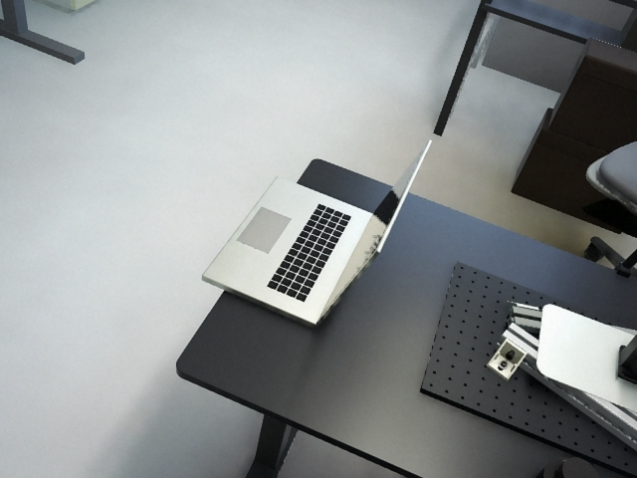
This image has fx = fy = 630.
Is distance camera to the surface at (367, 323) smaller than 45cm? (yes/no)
No.
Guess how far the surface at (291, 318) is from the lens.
Around 103.3cm.
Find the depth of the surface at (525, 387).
Around 100.9cm.
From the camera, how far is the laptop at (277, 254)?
Around 111.5cm.
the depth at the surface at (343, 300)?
Around 108.7cm.
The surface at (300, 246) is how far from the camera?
Around 113.7cm.
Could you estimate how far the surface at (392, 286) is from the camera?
Around 113.1cm.
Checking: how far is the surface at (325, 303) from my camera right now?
Around 105.6cm.
